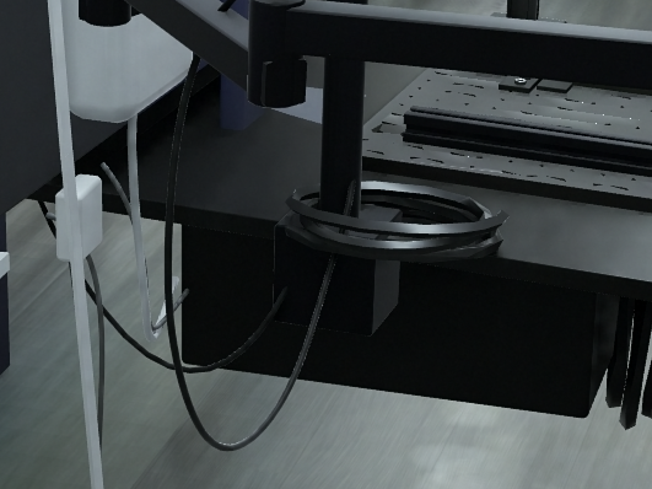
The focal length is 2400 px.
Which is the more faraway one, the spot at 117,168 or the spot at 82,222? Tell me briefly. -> The spot at 117,168 is further.
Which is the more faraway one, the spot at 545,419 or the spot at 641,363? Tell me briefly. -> The spot at 545,419 is further.
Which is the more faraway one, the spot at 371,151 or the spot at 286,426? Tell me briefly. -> The spot at 286,426 is further.
